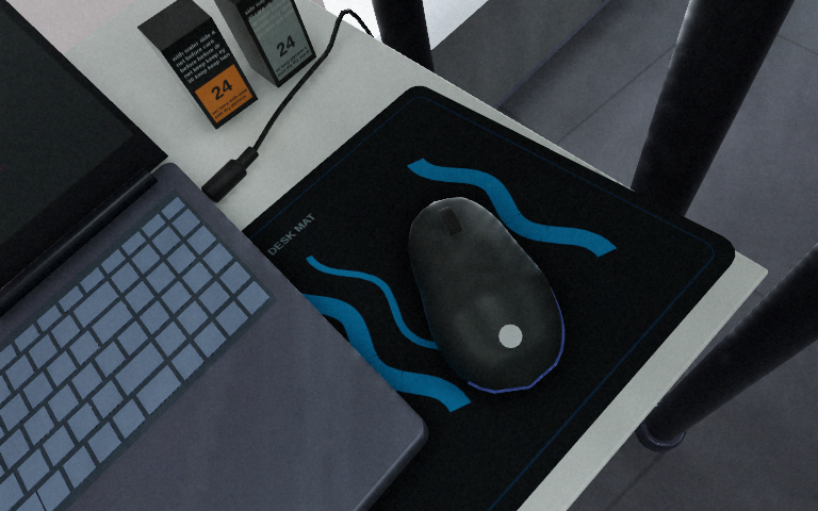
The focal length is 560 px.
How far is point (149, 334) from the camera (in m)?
0.280
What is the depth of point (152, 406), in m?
0.261
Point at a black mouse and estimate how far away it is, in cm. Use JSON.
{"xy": [503, 347], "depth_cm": 23.9}
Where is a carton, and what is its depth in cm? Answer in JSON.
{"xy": [291, 50], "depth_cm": 35.9}
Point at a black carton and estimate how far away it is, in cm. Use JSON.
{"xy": [218, 94], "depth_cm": 34.6}
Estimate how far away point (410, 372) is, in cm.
26.5
